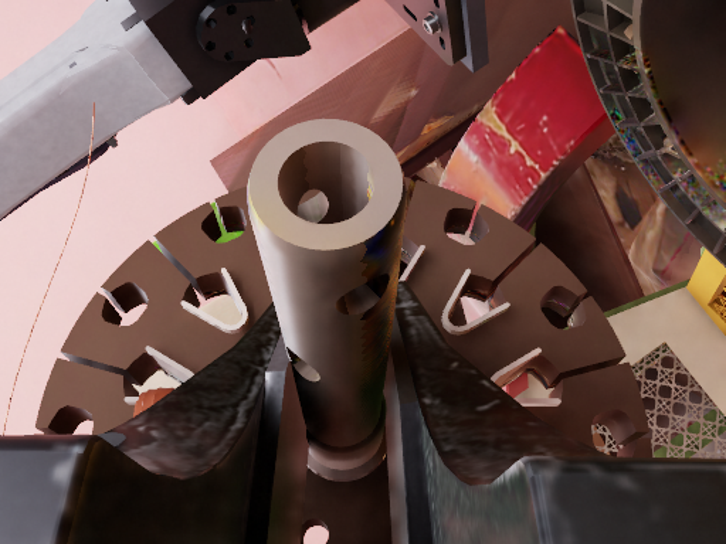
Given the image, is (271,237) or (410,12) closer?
(271,237)

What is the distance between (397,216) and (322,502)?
0.324ft

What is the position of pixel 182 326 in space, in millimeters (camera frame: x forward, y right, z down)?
(165, -40, 12)

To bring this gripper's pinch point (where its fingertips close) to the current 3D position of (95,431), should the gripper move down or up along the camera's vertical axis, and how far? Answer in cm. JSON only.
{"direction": "down", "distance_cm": 3.2}

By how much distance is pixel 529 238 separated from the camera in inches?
6.87

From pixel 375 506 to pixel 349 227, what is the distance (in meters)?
0.099

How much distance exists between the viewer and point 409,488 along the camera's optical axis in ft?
0.286

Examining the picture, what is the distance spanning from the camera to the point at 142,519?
4.5cm

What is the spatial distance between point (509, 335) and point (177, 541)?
0.119 metres

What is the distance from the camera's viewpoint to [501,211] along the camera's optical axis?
0.349 meters

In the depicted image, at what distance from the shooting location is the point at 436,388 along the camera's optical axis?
3.70 inches

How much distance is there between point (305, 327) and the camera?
8.0 centimetres

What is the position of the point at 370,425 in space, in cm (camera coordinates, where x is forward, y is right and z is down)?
(12.9, 0.1, 2.6)

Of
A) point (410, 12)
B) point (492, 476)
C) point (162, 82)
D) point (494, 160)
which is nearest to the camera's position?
point (492, 476)

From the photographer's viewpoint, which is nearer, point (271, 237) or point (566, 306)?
point (271, 237)

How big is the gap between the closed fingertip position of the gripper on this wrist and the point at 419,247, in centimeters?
3.3

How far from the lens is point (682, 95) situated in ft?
0.737

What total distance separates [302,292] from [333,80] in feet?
4.625

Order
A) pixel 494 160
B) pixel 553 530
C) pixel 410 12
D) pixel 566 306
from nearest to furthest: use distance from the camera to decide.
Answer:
1. pixel 553 530
2. pixel 566 306
3. pixel 494 160
4. pixel 410 12

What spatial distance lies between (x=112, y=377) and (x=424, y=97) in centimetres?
91.5

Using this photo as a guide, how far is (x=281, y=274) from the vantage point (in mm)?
70

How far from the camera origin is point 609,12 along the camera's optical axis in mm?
218

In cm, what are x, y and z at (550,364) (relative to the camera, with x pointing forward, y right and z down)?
(16.2, 4.1, 2.0)

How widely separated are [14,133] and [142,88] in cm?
7.5

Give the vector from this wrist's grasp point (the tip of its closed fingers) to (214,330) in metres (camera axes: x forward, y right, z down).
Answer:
(0.019, -0.029, 0.012)

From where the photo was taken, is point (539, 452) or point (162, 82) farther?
point (162, 82)

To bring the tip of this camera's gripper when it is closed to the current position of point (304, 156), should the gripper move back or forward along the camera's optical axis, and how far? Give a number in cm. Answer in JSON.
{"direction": "back", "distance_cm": 7.7}
